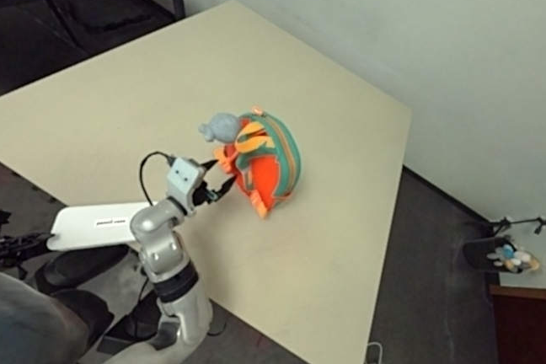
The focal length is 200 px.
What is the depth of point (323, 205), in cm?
65.9
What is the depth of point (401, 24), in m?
1.167
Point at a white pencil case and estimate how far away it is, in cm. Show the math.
Position in the image: (84, 229)
Endpoints: (97, 205), (99, 245)
Span in pixels = sqrt((99 - 97)**2 + (245 - 205)**2) = 40 px
Physical span ~ 9.2 cm
Depth = focal length * physical span / span in pixels = 200 * 9.2 / 40 = 46.0 cm
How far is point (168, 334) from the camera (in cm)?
30.0
